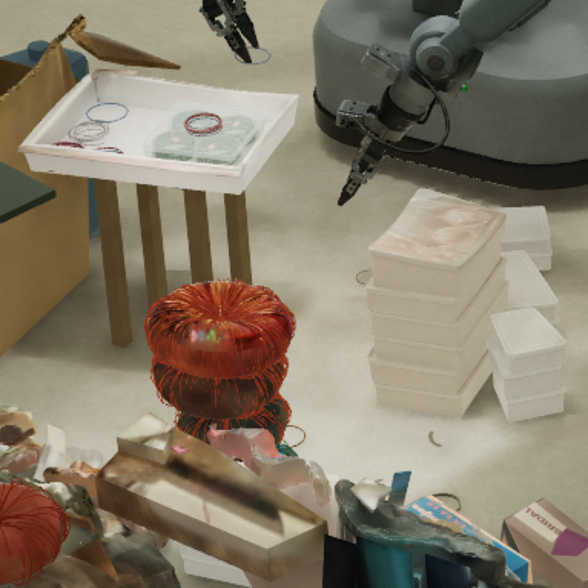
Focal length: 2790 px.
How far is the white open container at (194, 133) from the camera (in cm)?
417.9
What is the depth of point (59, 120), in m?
4.140
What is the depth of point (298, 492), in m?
3.328
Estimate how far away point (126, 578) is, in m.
3.314
